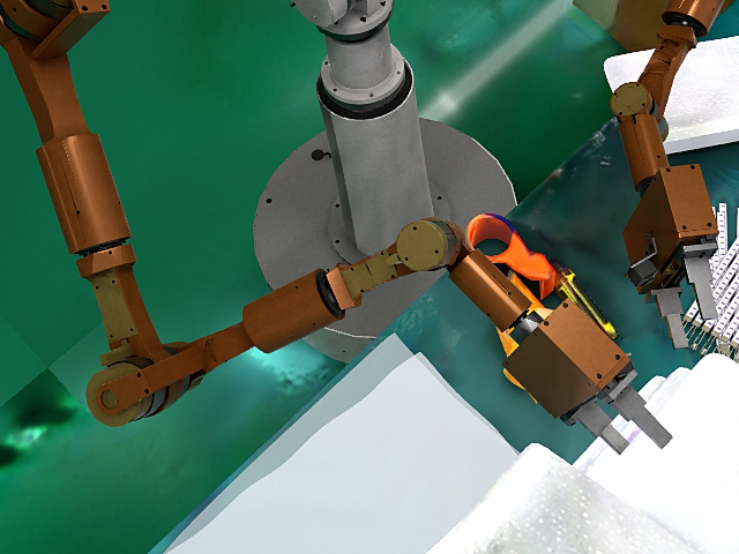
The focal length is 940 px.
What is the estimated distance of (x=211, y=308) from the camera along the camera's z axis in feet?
7.334

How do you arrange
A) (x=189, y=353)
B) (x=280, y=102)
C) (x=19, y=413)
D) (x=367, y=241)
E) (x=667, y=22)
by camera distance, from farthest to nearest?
1. (x=280, y=102)
2. (x=19, y=413)
3. (x=367, y=241)
4. (x=667, y=22)
5. (x=189, y=353)

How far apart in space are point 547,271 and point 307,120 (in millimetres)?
1360

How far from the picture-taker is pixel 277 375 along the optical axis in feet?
6.979

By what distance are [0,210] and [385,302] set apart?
3.960 ft

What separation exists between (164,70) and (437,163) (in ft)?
3.436

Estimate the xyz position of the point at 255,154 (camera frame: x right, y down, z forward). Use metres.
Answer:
(-0.298, -0.322, 2.455)

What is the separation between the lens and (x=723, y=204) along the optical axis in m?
1.344

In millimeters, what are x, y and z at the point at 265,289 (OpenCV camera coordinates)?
(-250, 29, 2246)

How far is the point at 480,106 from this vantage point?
2449mm

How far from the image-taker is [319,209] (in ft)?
6.348

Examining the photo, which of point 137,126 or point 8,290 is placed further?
point 137,126

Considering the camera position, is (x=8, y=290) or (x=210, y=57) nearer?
(x=8, y=290)

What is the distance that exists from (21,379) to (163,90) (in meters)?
0.891

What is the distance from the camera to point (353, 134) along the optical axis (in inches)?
60.32

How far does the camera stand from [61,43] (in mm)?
929

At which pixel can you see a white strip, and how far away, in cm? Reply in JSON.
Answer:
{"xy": [724, 316], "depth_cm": 125.3}

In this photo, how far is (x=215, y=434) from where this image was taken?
2073 mm
